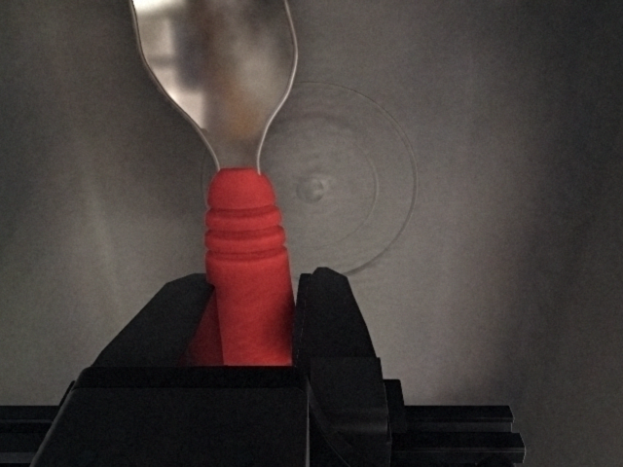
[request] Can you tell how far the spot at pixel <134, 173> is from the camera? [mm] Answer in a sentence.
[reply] It's about 162 millimeters away.
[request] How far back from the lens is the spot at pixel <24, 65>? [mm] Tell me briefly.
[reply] Around 139 millimeters.
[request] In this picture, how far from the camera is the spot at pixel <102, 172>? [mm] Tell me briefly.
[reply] 162 millimeters.
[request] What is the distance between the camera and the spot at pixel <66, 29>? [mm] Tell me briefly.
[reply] Around 143 millimeters.
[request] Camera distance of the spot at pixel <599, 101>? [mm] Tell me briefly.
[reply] 146 millimeters from the camera.
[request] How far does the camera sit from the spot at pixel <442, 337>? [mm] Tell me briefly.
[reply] 189 millimeters.
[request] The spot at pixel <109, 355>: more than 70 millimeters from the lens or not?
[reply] Yes.
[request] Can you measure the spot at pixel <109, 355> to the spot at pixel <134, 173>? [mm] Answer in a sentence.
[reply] They're about 73 millimeters apart.
